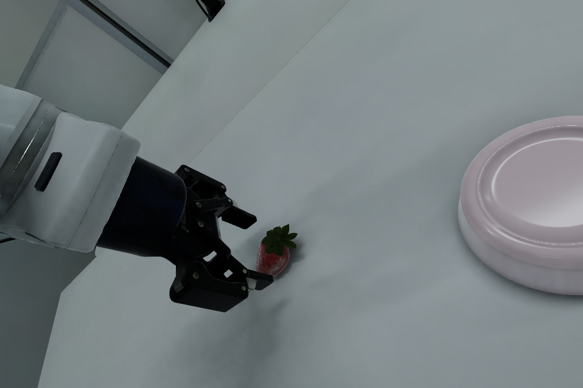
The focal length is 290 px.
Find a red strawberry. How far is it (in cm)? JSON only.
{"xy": [274, 247], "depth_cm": 32.7}
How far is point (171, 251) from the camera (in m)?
0.230
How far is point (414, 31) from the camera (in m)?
0.353
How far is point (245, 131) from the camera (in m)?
0.523
